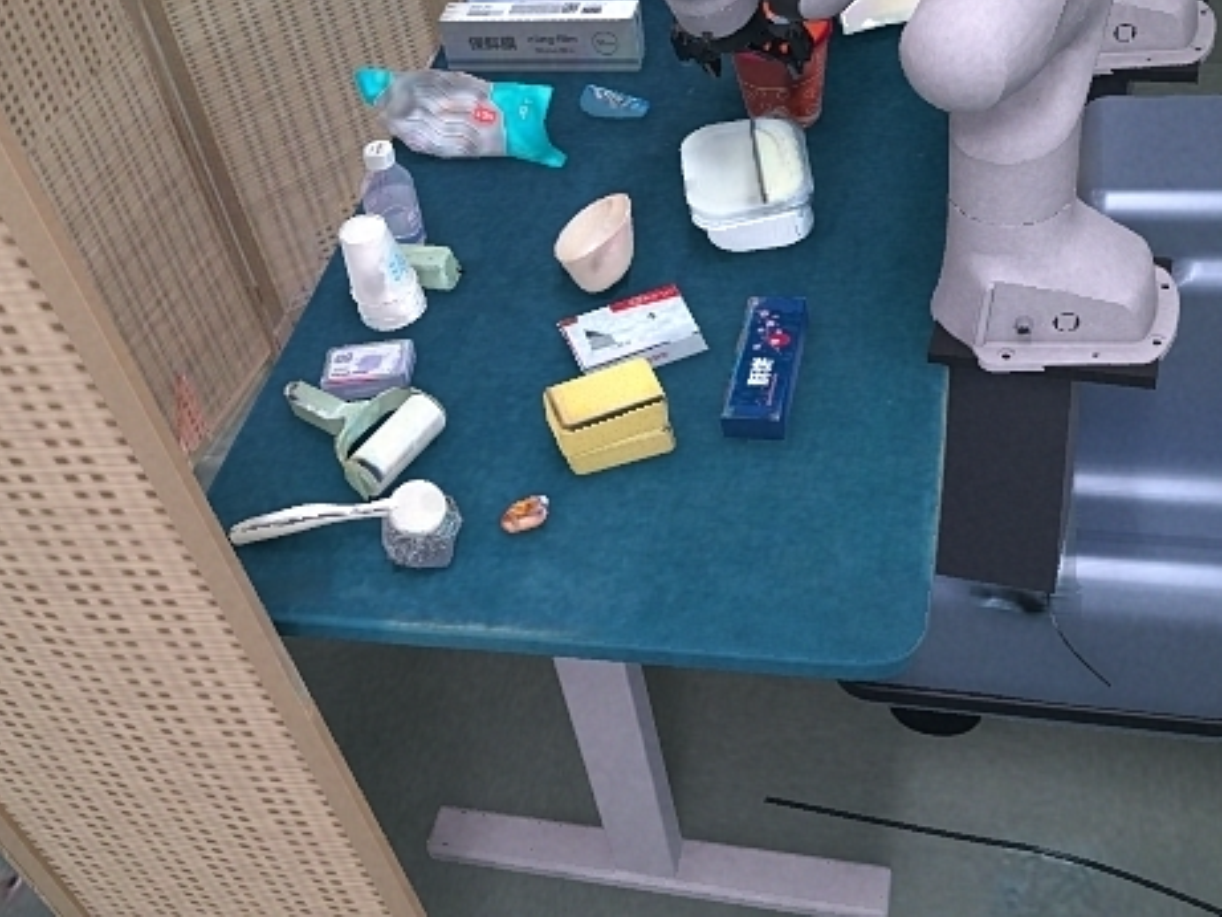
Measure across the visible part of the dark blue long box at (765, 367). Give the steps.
Physical span ≈ 6.2 cm
Edges: (734, 360), (797, 374)
Span in pixels = √((797 - 734)² + (374 - 360)²) = 65 px
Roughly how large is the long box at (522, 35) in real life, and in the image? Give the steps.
Physical span ≈ 27.0 cm
Edges: (440, 35), (643, 35)
Span in pixels = 643 - 440 = 203 px
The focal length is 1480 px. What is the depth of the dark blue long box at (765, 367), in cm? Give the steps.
Distance from the camera = focal length × physical span / span in pixels = 1480 × 6.2 / 65 = 141.2 cm
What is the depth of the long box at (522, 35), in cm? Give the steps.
Distance from the camera = focal length × physical span / span in pixels = 1480 × 27.0 / 203 = 196.8 cm
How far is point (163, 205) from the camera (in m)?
2.390
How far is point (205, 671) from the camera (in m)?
1.322
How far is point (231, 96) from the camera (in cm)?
245.2
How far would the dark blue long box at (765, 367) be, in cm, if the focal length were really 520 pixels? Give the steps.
Distance from the camera = focal length × physical span / span in pixels = 520 × 6.2 / 65 = 49.6 cm
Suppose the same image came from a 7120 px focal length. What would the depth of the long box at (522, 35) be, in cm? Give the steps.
Distance from the camera = focal length × physical span / span in pixels = 7120 × 27.0 / 203 = 947.0 cm
